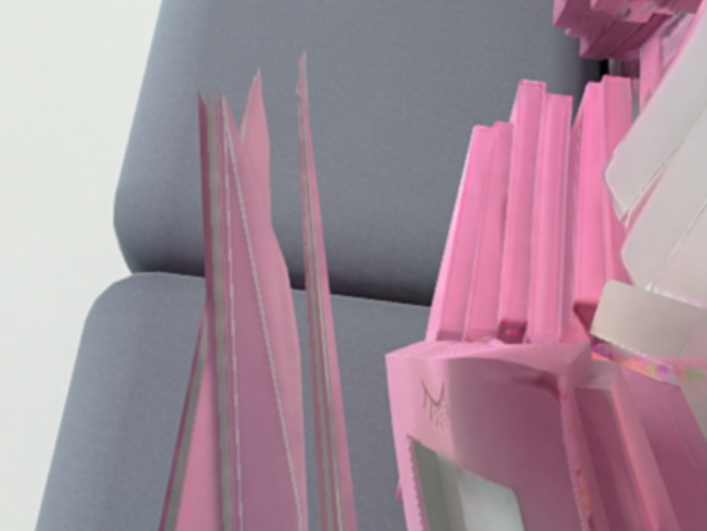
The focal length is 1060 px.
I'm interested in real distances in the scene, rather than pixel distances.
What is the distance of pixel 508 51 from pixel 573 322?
1.804 feet

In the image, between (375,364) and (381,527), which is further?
(375,364)

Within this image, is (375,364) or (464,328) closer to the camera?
(464,328)

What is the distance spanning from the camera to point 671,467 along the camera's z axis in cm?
41.8

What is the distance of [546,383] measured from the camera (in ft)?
1.068

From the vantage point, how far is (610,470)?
0.324m

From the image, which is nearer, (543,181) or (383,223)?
(543,181)

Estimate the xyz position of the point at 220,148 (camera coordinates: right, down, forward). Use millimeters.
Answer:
(-7, -6, 54)

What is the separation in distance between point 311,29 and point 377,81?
89 millimetres

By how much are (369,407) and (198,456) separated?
0.805m

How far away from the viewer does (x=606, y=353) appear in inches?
17.89

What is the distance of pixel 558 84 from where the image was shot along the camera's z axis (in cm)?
104.4

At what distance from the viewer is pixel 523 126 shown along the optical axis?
25.69 inches

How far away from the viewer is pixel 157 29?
1072mm

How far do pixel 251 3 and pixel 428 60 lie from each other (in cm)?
18.8

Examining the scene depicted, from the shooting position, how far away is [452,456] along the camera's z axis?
0.425 metres

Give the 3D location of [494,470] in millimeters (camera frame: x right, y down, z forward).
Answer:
(49, 71, 370)
